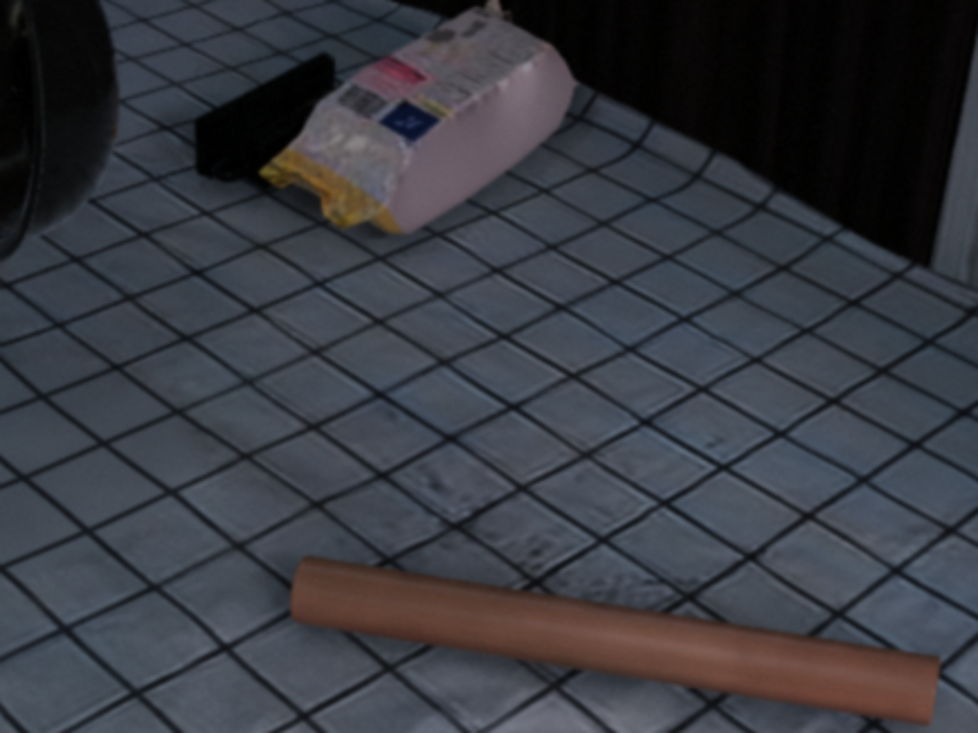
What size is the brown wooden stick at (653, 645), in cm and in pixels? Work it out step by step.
Actual span ≈ 23.8 cm
Edges: (292, 587), (935, 691)
Apparent span = √((935 − 292)² + (691 − 587)²) = 651 px
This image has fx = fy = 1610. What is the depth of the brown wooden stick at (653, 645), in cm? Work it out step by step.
Distance = focal length × actual span ÷ apparent span = 1610 × 23.8 ÷ 651 = 58.9 cm
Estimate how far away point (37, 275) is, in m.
0.792
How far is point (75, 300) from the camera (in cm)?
77.7
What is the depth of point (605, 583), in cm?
64.6
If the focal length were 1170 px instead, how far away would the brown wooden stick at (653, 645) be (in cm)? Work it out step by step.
Distance = focal length × actual span ÷ apparent span = 1170 × 23.8 ÷ 651 = 42.8 cm
